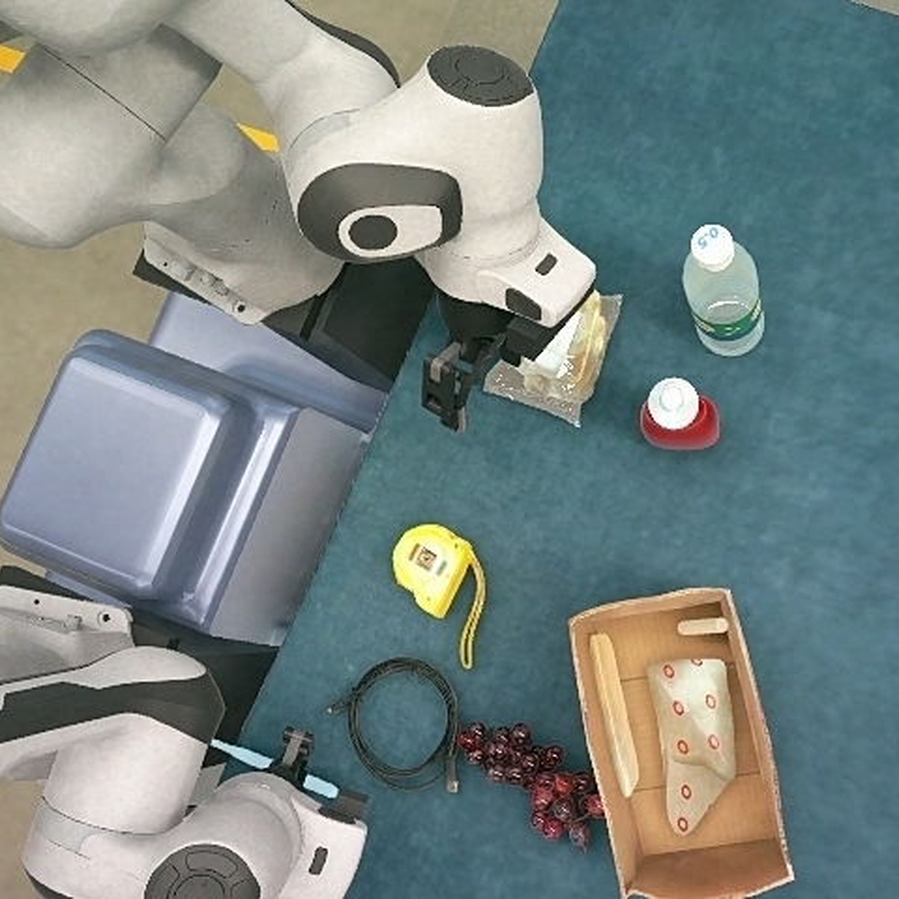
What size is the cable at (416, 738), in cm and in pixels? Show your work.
Real size: about 14.1 cm
Edges: (370, 670), (452, 792)
Size in pixels = sqrt((452 - 370)^2 + (792 - 670)^2) = 147 px
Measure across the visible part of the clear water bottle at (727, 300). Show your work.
Real size: about 6.2 cm
Edges: (690, 308), (760, 293)
Size in pixels = sqrt((760 - 690)^2 + (308 - 293)^2) = 72 px
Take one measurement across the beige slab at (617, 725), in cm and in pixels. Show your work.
Real size: about 13.6 cm
Edges: (598, 635), (631, 792)
Size in pixels = sqrt((631 - 598)^2 + (792 - 635)^2) = 160 px
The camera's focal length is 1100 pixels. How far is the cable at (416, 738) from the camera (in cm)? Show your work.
Distance = focal length * real size / size in pixels = 1100 * 14.1 / 147 = 105.5 cm
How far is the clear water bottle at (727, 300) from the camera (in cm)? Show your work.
Distance = focal length * real size / size in pixels = 1100 * 6.2 / 72 = 94.7 cm
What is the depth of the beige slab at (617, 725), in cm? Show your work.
Distance = focal length * real size / size in pixels = 1100 * 13.6 / 160 = 93.5 cm
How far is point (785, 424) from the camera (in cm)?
106.8
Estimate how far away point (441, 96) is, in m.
0.708
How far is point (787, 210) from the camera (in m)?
1.101
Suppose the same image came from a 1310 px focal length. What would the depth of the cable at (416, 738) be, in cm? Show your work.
Distance = focal length * real size / size in pixels = 1310 * 14.1 / 147 = 125.7 cm
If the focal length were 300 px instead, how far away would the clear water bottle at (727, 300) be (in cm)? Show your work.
Distance = focal length * real size / size in pixels = 300 * 6.2 / 72 = 25.8 cm
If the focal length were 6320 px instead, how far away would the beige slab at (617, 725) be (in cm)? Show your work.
Distance = focal length * real size / size in pixels = 6320 * 13.6 / 160 = 537.2 cm
